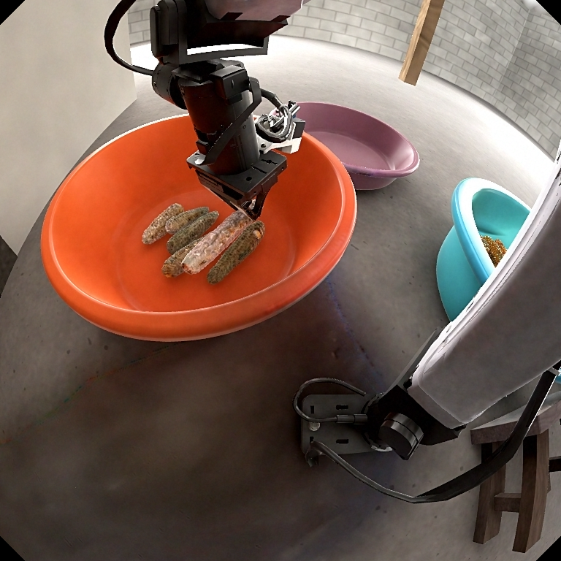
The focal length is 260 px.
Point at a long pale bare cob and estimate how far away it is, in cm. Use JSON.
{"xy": [194, 266], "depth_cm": 28.6}
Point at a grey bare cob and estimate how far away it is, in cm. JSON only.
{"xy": [180, 237], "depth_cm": 35.9}
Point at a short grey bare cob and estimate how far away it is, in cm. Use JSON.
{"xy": [175, 221], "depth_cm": 36.4}
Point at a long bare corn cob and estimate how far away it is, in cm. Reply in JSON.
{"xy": [215, 275], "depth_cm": 34.3}
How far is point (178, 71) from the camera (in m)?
0.165
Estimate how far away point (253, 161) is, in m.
0.244
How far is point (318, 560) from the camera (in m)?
0.176
